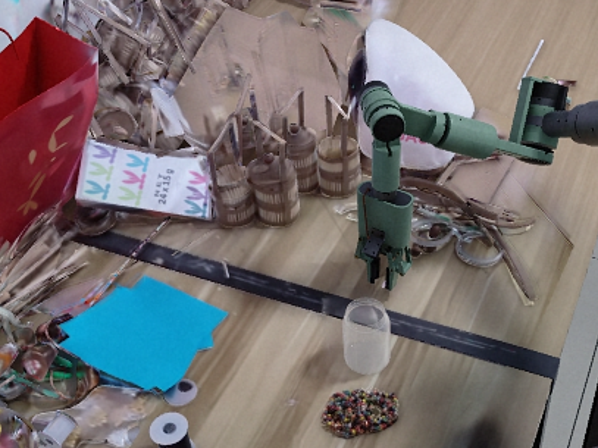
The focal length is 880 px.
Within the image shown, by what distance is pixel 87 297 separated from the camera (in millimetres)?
1665

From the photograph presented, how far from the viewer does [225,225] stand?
70.09 inches

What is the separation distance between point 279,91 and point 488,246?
631 millimetres

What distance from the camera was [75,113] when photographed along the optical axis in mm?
1625

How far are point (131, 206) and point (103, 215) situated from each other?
0.285 feet

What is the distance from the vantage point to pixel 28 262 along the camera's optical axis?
1.715 m

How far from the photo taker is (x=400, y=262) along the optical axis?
1524 millimetres

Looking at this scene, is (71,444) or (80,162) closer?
(71,444)

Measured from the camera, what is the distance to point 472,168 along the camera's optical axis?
185.0 centimetres

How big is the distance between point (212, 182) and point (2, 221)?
1.294ft

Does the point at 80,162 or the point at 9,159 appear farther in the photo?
the point at 80,162

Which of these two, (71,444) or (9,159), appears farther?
(9,159)

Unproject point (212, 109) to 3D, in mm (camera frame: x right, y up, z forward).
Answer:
(-193, 255, 1964)

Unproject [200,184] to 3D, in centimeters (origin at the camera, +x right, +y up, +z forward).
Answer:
(-20.3, 8.2, 182.2)

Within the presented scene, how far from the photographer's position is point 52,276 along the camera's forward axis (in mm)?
1709

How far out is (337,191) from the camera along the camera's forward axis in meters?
1.811

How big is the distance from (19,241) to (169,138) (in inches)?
17.28
